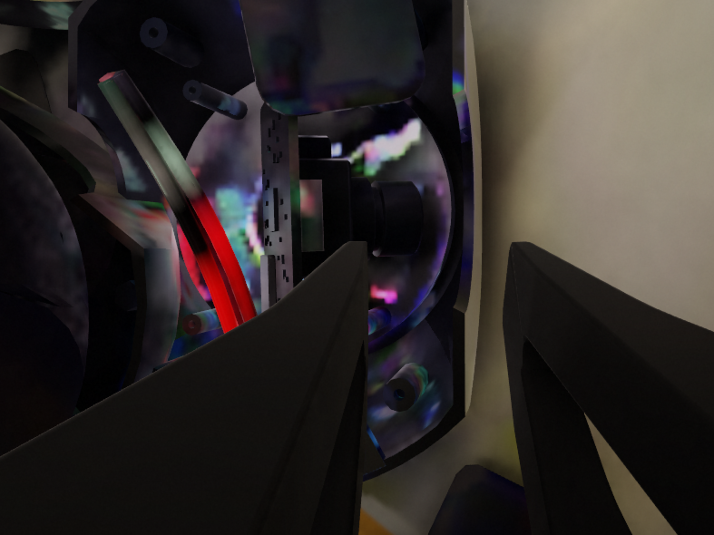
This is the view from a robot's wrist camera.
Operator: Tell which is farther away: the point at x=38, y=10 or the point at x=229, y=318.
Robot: the point at x=38, y=10
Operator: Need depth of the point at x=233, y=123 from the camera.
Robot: roughly 159 millimeters
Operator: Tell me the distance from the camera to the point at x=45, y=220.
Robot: roughly 111 millimeters
